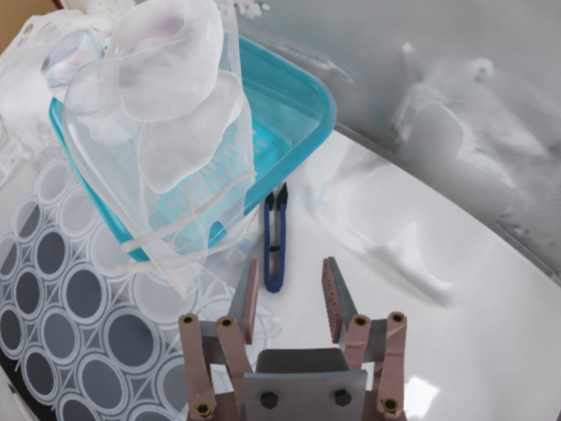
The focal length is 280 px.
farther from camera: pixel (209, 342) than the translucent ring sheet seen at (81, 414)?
no
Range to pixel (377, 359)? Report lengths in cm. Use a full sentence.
Pixel (377, 359) has a depth from the camera of 12.3 centimetres.
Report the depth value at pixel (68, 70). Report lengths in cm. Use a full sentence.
The distance between the lens and pixel (68, 70) is 18.6 centimetres.
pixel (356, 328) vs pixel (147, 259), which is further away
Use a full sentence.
Between pixel (356, 328) and pixel (147, 259), the one lying at greater depth is pixel (147, 259).
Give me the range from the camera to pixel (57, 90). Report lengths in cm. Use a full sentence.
Pixel (57, 90) has a depth from the camera of 20.0 centimetres.
